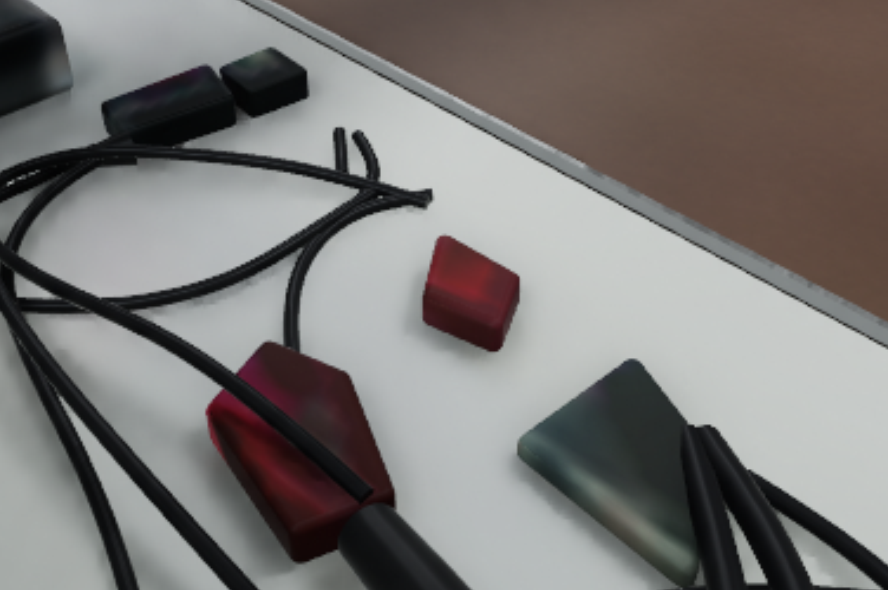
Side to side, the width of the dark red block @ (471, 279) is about 2.8 cm.
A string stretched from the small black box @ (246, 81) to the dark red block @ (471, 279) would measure 14.7 cm.
